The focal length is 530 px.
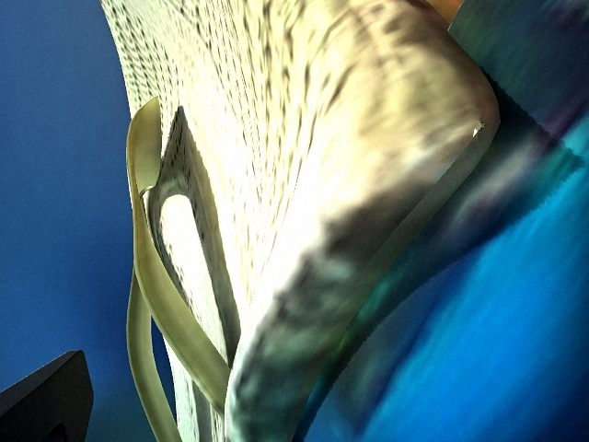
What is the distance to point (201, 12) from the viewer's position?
0.744 ft

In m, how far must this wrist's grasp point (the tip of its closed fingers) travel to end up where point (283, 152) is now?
0.05

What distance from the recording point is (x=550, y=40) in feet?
0.18

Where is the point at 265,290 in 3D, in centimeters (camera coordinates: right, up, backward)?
(-0.4, -0.9, -7.2)

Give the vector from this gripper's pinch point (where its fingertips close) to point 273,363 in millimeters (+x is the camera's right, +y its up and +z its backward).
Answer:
(-4, 10, 36)

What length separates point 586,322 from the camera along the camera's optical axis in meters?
0.05

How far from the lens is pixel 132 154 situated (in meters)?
0.23

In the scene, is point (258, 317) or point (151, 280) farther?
point (151, 280)

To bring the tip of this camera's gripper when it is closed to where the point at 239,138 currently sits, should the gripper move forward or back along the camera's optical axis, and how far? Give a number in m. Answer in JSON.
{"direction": "forward", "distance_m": 0.085}

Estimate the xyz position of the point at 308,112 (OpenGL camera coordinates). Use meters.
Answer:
(0.002, 0.016, -0.079)

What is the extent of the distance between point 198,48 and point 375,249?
0.658 feet

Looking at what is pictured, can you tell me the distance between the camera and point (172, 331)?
0.545 ft

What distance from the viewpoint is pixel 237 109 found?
0.19 metres

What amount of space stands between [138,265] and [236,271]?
1.33 inches

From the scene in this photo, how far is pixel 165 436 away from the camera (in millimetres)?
277

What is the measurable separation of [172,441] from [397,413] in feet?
0.82

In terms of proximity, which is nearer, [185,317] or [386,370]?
[386,370]

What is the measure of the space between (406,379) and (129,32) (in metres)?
0.33

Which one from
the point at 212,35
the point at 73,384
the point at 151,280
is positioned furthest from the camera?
the point at 212,35

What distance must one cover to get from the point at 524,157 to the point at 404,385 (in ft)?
0.10

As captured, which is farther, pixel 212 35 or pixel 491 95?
pixel 212 35

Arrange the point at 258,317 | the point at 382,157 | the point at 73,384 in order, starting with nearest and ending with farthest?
the point at 382,157 → the point at 258,317 → the point at 73,384

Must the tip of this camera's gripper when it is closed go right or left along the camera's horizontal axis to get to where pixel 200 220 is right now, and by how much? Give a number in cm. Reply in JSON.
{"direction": "left", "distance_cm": 4.3}

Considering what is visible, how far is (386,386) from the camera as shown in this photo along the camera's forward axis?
69mm

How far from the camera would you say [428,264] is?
63 millimetres

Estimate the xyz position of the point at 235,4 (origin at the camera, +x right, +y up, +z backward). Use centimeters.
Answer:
(-1.5, 5.4, -13.2)
